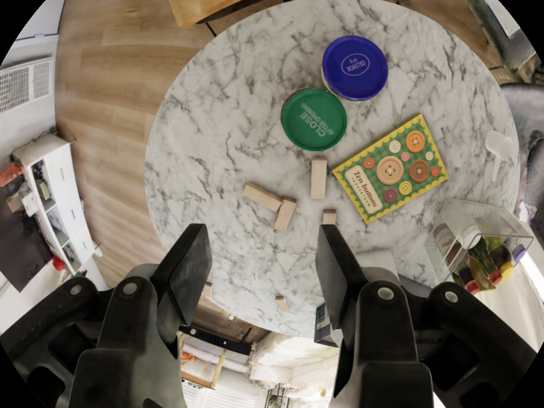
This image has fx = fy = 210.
Sideways move to line up with the green lid located at <306, 124>, please. Answer in inches.
right 2.0 inches
Distance and direction, both horizontal and vertical, from the gripper's aim to the green bottle located at <487, 261>? Answer in inches.
right 15.8 inches, then down 5.3 inches
how far forward along the gripper's axis is the blue lid located at <353, 63> relative to the finger tips
Answer in inches.
roughly 7.0 inches
